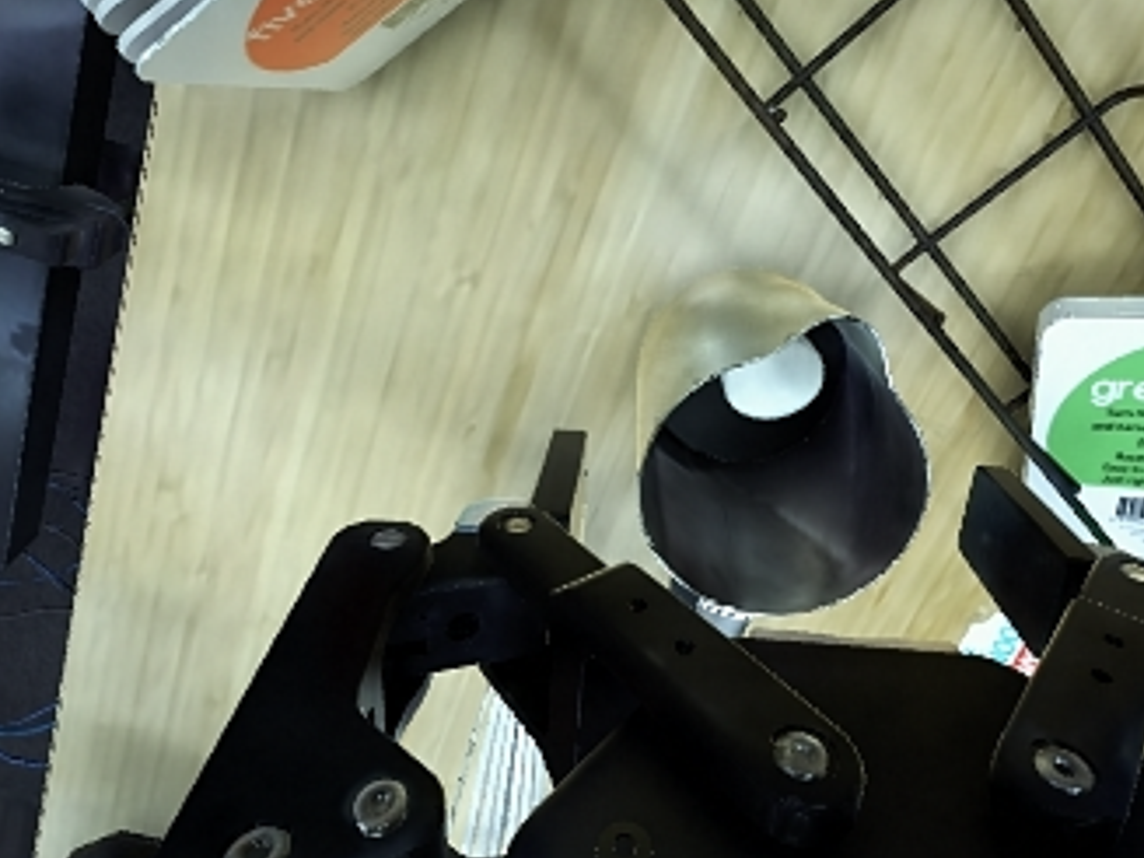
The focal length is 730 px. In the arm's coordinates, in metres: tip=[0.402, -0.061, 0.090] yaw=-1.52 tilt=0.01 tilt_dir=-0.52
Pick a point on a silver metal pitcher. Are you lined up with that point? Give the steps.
Silver metal pitcher: at (739, 551)
Going straight down, the gripper lands at: (748, 391)
Gap right in the picture ≈ 0.001 m
Gap up in the picture ≈ -0.041 m
Picture right, in the arm's axes = (cos(yaw), sin(yaw)) = (cos(-1.52), sin(-1.52)) = (0.051, -0.999)
Picture up, in the arm's axes = (-sin(yaw), cos(yaw)) = (0.999, 0.051)
Move = gap right * picture right + gap up * picture up = 0.001 * (0.051, -0.999) + (-0.041) * (0.999, 0.051) = (-0.041, -0.003) m
Goal = tip + move = (0.402, -0.061) + (-0.041, -0.003) = (0.361, -0.064) m
Length of the move = sqrt((-0.041)^2 + (-0.003)^2) = 0.041 m
Lined up (within 0.02 m)? 0.041 >= 0.02, so no
